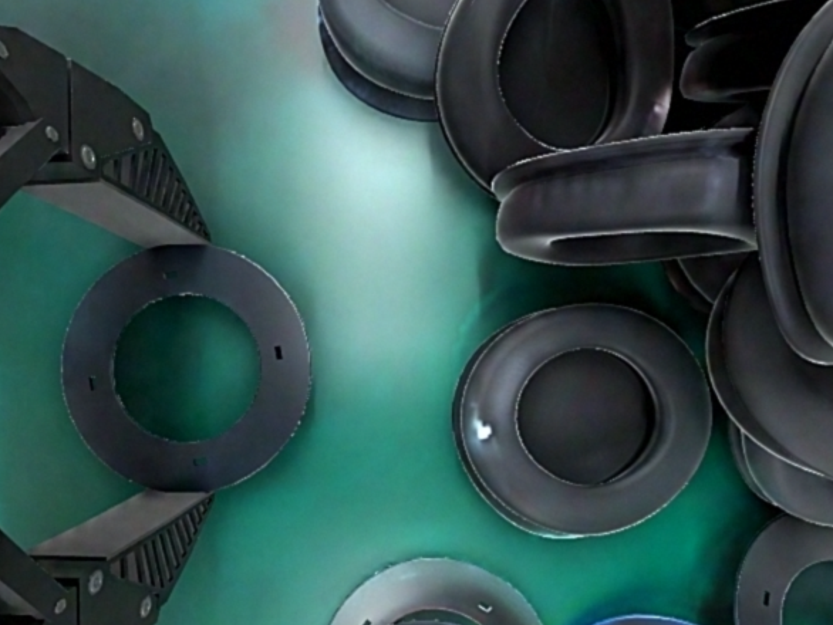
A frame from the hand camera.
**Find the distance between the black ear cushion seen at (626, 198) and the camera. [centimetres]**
Maybe 12.1 cm.

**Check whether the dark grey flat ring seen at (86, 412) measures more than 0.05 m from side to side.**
yes

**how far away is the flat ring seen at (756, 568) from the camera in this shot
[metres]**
It's 0.180 m away.

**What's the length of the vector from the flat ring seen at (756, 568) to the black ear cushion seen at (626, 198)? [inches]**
approx 6.2 in

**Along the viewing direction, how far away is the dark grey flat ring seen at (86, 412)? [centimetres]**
It's 18.2 cm away.

